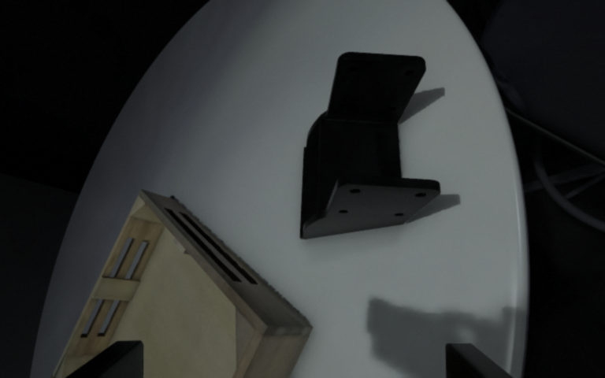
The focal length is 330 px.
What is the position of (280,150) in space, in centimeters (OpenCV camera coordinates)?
(-2.3, -4.2, 35.9)

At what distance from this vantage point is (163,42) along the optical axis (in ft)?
3.38

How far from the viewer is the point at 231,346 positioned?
31.3cm

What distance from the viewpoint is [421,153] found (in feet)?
0.82

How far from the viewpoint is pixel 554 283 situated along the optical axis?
3.331 ft

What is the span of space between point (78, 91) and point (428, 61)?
47.56 inches

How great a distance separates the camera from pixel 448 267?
212 millimetres

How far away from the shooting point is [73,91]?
110.1 cm

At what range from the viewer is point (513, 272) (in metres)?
0.19

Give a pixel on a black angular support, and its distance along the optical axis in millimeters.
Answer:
[364,182], 175 millimeters

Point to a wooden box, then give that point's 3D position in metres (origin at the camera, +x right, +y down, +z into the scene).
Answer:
[189,298], at (-0.129, 0.125, 0.381)

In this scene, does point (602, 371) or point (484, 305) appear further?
point (602, 371)

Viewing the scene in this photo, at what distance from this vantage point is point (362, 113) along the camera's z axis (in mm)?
257

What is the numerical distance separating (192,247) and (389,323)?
190 millimetres

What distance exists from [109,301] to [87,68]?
89.8 cm

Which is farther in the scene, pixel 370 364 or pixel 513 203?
pixel 370 364

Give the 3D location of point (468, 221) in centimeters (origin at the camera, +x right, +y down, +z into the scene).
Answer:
(10.6, 2.1, 21.3)

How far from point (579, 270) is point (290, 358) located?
3.645 ft
